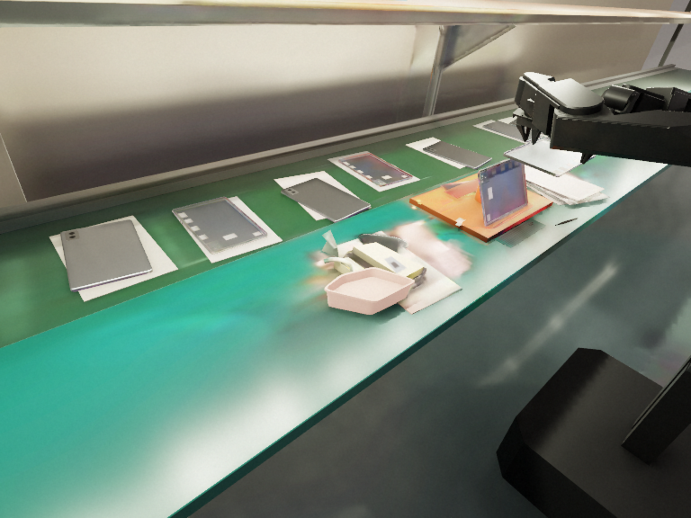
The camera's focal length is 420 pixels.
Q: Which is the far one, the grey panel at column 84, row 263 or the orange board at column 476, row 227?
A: the orange board
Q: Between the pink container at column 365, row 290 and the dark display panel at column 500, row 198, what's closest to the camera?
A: the pink container
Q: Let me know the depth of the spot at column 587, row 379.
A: ~1.480 m
